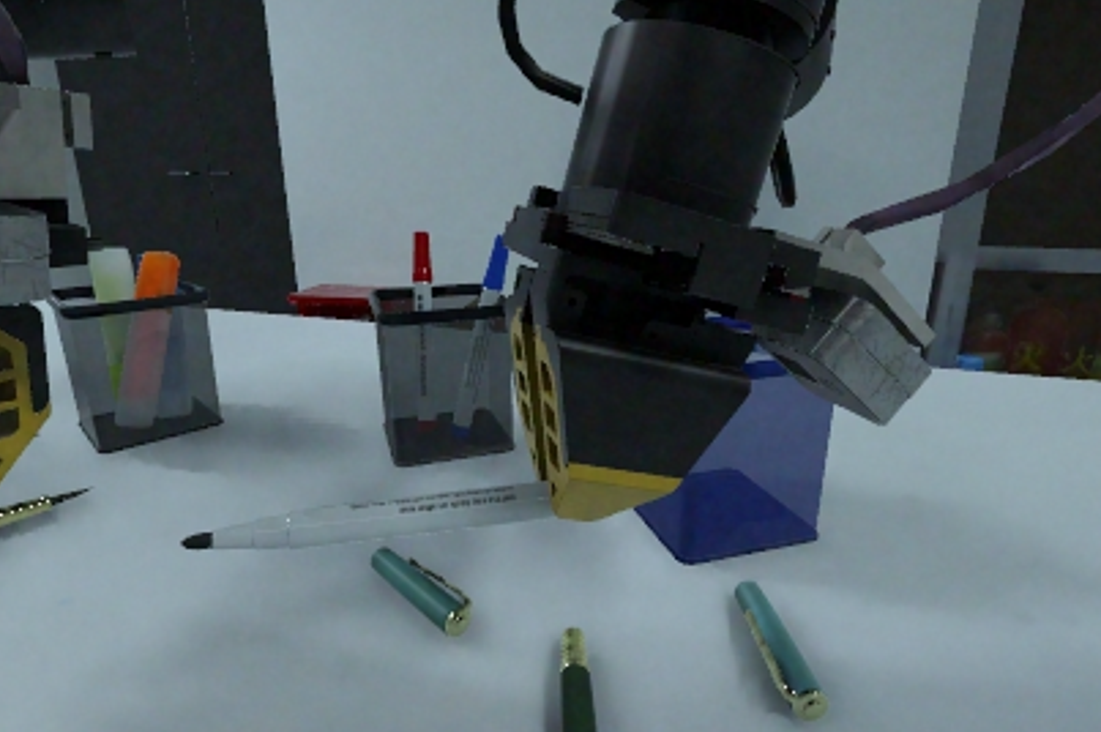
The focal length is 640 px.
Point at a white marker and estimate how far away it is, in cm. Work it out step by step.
Location: (285, 528)
Edges: (180, 543), (549, 499)
Apparent span = √((549 - 180)² + (543 - 499)²) = 372 px
Real span ≈ 10.7 cm
Depth = focal length × real span / apparent span = 640 × 10.7 / 372 = 18.4 cm
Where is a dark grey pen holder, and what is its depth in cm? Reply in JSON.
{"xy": [454, 394], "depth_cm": 39.4}
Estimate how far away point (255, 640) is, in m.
0.25
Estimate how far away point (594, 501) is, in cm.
19.0
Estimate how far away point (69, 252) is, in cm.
18.4
